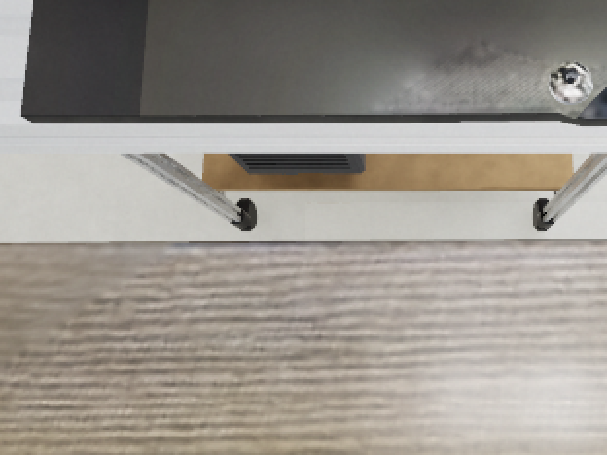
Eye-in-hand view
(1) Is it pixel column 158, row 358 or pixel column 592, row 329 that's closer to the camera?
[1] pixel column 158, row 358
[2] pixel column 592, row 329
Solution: 2
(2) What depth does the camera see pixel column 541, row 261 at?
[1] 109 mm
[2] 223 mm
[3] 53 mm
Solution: 1
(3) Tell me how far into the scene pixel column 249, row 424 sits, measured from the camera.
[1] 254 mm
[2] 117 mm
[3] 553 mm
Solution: 2
